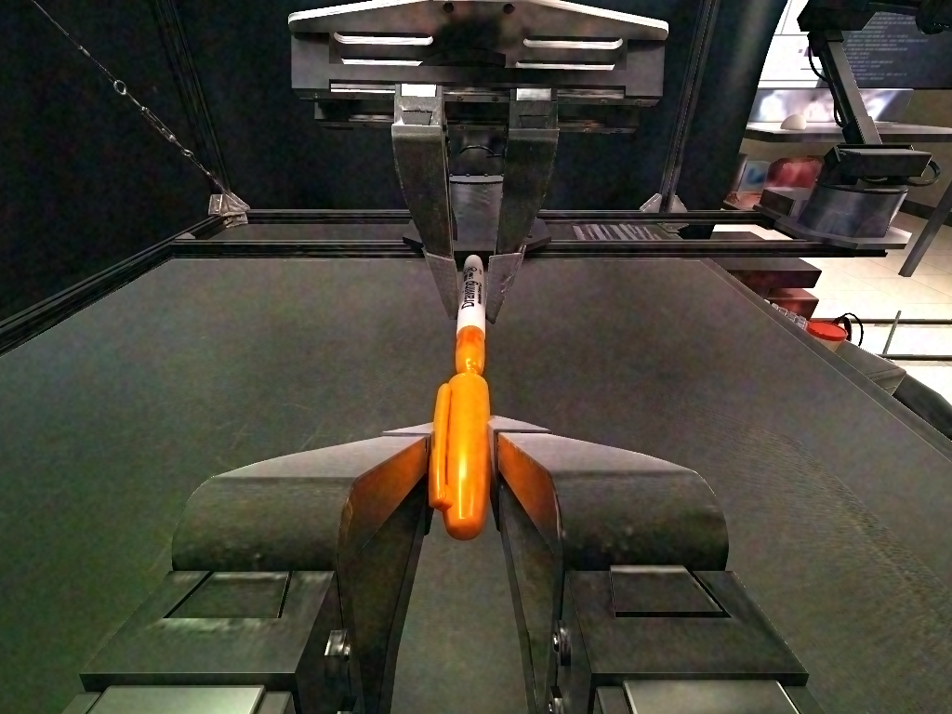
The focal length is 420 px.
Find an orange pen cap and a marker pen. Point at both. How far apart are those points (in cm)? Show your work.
Orange pen cap: at (457, 486), depth ≈ 9.3 cm
Marker pen: at (469, 310), depth ≈ 17.9 cm
Offset across the image ≈ 4.8 cm
Depth offset = 17.9 − 9.3 = 8.6 cm
Distance = √(offset across the image² + depth offset²) = √(4.8² + 8.6²) = 9.8 cm
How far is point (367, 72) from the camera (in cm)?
17.0
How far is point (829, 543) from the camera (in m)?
0.220
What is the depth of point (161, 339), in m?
0.396
